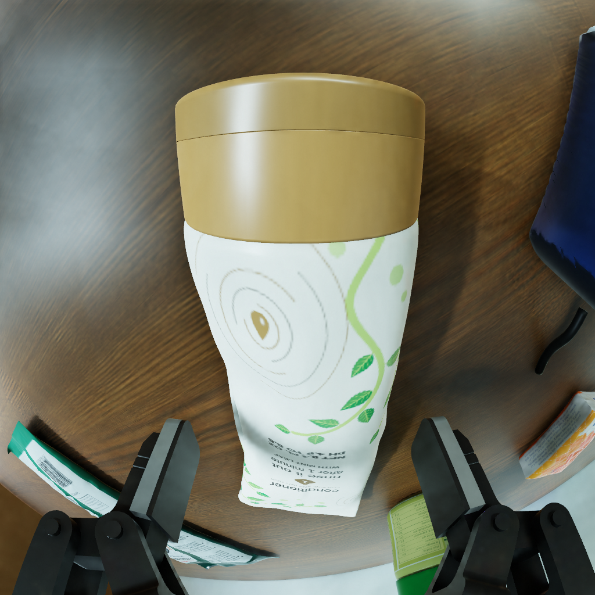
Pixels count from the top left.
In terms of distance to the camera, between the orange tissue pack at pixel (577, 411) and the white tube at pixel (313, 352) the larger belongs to the orange tissue pack.
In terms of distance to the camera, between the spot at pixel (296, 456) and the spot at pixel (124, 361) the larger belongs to the spot at pixel (124, 361).
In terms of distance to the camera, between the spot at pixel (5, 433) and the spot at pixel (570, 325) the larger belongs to the spot at pixel (5, 433).
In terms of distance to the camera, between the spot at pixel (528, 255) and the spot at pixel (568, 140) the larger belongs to the spot at pixel (528, 255).
